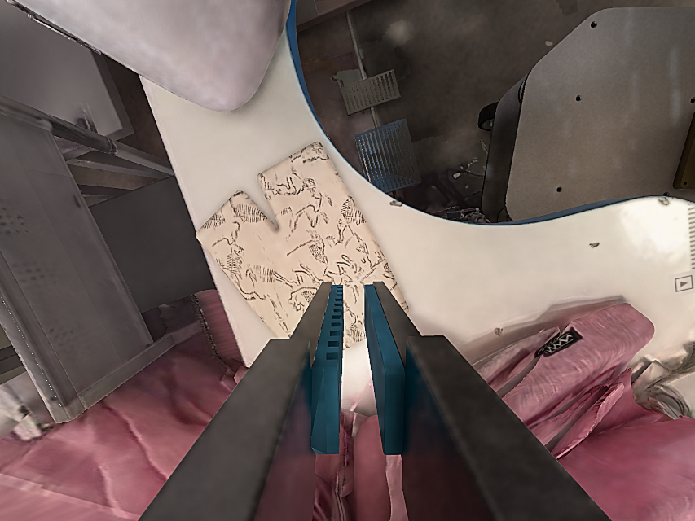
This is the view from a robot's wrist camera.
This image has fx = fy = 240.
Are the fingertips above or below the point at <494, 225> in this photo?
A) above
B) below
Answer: B) below
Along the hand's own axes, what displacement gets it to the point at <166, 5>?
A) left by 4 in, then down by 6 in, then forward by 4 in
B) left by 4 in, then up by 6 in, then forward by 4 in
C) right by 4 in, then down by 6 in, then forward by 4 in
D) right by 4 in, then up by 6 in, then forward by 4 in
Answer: B) left by 4 in, then up by 6 in, then forward by 4 in
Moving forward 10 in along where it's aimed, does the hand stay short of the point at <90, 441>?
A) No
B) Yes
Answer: A) No
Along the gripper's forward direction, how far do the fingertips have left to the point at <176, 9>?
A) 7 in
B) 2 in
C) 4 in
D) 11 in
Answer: C) 4 in
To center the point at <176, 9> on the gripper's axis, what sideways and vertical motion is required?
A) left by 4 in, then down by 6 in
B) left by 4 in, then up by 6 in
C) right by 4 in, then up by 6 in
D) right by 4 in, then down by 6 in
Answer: B) left by 4 in, then up by 6 in
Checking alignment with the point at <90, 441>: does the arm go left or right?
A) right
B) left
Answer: B) left
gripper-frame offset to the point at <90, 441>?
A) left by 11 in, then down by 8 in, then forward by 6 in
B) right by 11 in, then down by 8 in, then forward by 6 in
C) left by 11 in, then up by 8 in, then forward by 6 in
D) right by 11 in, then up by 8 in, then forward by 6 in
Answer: A) left by 11 in, then down by 8 in, then forward by 6 in
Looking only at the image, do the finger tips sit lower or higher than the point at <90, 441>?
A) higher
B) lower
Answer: A) higher
